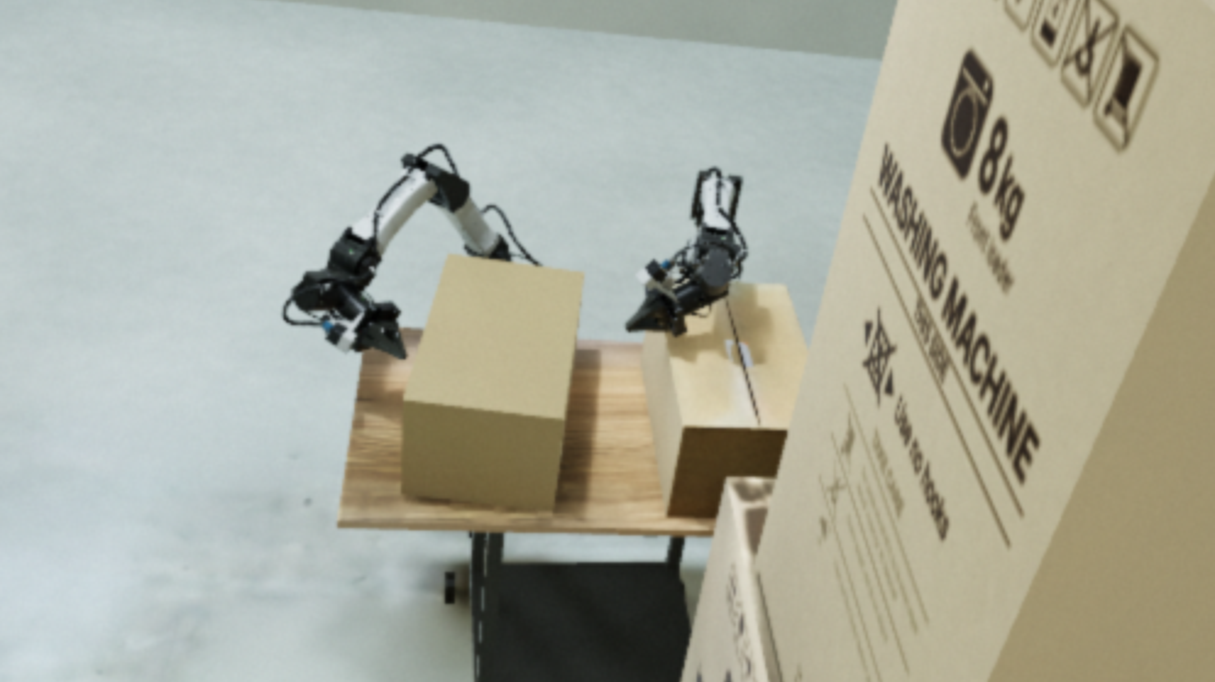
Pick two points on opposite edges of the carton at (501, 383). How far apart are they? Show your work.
Real size ≈ 27.9 cm
Opposite edges: (410, 371), (569, 393)
Apparent size = √((569 − 410)² + (393 − 371)²) = 161 px
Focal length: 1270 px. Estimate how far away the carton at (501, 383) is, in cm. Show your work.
Distance from the camera = focal length × real size / apparent size = 1270 × 27.9 / 161 = 220.1 cm
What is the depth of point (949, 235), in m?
1.101
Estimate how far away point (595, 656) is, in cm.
285.2
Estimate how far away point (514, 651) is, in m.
2.822
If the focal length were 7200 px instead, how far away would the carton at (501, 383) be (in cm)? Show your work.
Distance from the camera = focal length × real size / apparent size = 7200 × 27.9 / 161 = 1247.7 cm
